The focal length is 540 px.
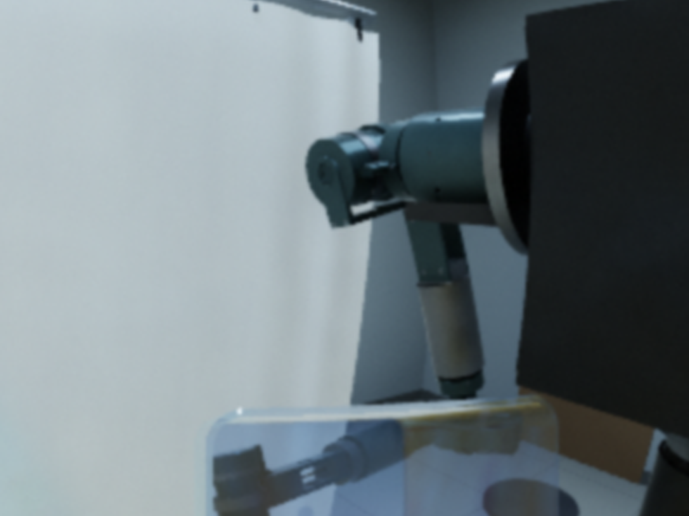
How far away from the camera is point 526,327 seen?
381mm

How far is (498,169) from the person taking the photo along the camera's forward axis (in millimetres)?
393

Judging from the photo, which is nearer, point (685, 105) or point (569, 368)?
point (685, 105)

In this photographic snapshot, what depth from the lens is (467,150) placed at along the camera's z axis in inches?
17.99

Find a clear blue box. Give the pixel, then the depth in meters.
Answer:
(299, 498), 0.246 meters

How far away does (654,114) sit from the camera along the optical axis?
0.995 ft

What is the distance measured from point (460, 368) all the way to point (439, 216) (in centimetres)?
22.5

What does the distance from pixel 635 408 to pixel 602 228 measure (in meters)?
0.115

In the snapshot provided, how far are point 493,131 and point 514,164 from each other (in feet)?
0.107

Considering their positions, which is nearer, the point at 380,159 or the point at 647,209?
the point at 647,209

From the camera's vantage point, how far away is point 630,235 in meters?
0.321

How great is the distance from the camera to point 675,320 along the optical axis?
0.298 m

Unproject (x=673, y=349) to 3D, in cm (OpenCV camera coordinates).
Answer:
(20.9, 4.9, 29.8)

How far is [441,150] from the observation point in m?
0.478

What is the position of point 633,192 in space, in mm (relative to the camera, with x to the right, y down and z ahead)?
(188, -43, 319)

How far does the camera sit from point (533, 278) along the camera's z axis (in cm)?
37.7

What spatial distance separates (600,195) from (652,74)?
0.086 meters

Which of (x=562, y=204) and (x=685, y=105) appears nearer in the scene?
(x=685, y=105)
